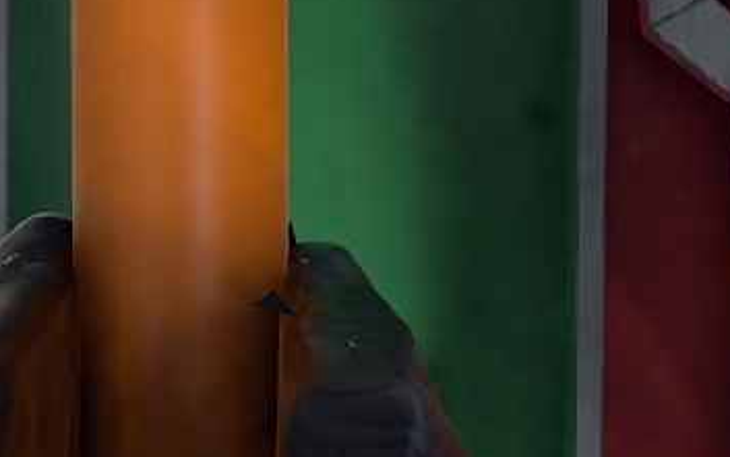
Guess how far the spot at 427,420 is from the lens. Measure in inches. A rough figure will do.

Maybe 3 inches.

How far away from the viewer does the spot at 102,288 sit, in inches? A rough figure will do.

4 inches or so.

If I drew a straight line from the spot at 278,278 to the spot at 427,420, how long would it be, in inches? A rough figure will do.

Roughly 1 inch in a straight line.

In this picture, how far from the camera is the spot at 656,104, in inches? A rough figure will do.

Its depth is about 7 inches.

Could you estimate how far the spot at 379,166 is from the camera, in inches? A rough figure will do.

The spot at 379,166 sits about 7 inches away.

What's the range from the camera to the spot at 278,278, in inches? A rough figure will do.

It's about 4 inches away.

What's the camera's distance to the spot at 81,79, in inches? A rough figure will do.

Roughly 4 inches.

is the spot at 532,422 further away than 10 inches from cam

No

